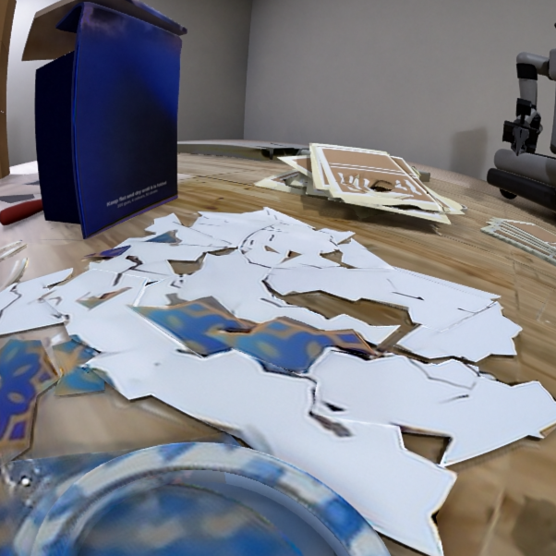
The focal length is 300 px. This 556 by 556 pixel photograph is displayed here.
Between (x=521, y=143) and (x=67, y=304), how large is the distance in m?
0.88

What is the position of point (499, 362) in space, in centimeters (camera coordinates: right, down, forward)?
(12.8, 4.9, 13.5)

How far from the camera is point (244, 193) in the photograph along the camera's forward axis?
471 millimetres

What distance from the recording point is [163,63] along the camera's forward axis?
0.30 m

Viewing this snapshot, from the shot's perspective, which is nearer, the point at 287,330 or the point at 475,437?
the point at 475,437

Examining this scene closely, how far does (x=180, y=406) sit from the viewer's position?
10.5 cm

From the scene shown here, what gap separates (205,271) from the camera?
210 millimetres

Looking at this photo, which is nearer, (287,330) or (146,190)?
(287,330)

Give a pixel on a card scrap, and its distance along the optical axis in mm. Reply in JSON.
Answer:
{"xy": [229, 232], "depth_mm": 292}

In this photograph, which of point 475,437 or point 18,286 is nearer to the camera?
point 475,437

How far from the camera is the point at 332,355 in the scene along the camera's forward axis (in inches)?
5.47

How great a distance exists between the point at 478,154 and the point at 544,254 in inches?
81.15

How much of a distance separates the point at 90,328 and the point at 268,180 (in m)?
0.45

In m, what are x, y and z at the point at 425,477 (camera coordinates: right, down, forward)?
(0.051, 0.069, 0.079)

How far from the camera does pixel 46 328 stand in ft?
0.46

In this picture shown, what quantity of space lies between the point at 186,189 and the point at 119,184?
0.20 metres

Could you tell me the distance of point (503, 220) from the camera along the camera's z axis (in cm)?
43.6

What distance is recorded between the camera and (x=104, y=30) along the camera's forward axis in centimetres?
19.3
